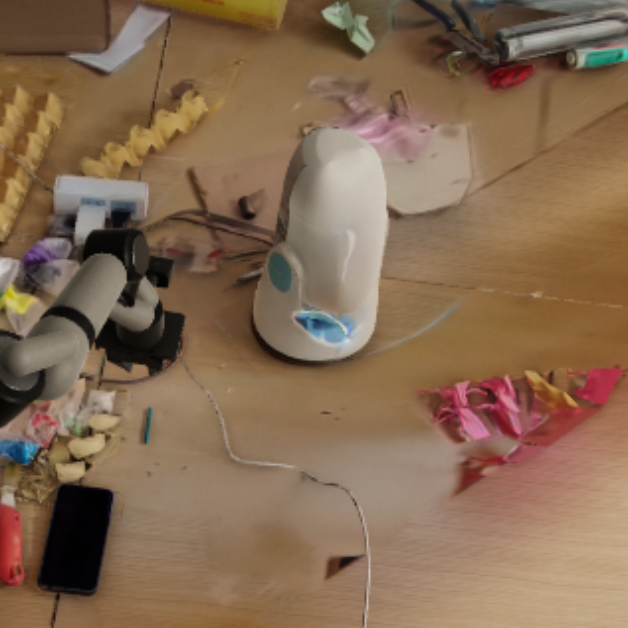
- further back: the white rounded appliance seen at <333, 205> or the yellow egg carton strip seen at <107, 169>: The yellow egg carton strip.
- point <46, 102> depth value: 2.71 metres.
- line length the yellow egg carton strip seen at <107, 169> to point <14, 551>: 0.65 metres.
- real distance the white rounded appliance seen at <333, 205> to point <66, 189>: 0.49 metres.
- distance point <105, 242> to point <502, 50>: 1.04 metres.
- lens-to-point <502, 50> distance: 2.90 metres.
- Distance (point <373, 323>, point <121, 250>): 0.54 metres.
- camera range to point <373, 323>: 2.51 metres.
